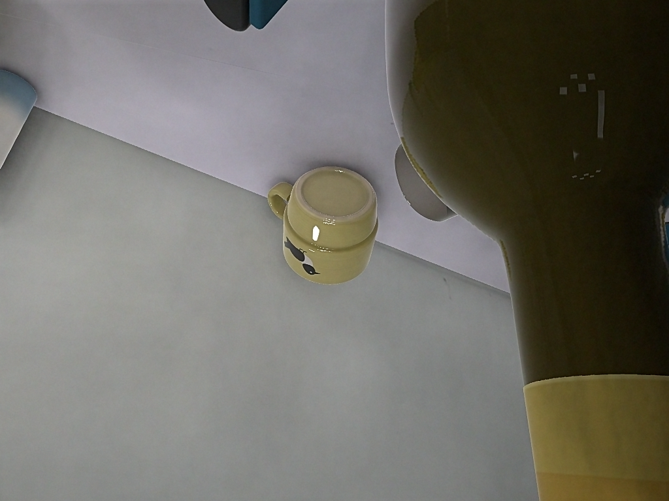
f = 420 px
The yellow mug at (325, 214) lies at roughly 13.0 inches from the camera.
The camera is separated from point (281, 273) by 16.2 inches.
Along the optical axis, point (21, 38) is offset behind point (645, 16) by 7.9 inches.
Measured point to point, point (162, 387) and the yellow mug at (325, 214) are 7.2 inches apart.
